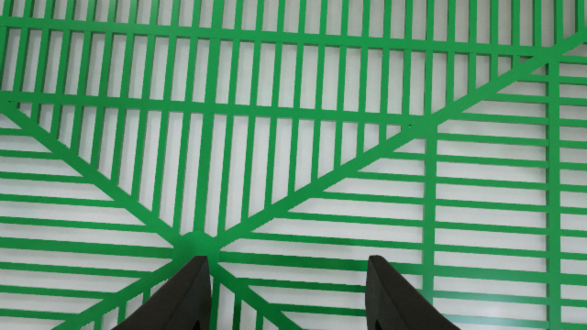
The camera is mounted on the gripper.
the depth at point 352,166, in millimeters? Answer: About 135 millimeters.
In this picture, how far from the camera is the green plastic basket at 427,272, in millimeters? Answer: About 131 millimeters.
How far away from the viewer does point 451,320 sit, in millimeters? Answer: About 130 millimeters.
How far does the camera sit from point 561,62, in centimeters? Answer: About 14.0 centimeters.
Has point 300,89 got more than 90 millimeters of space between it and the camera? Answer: Yep.
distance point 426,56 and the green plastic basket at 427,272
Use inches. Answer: About 2.3 inches.
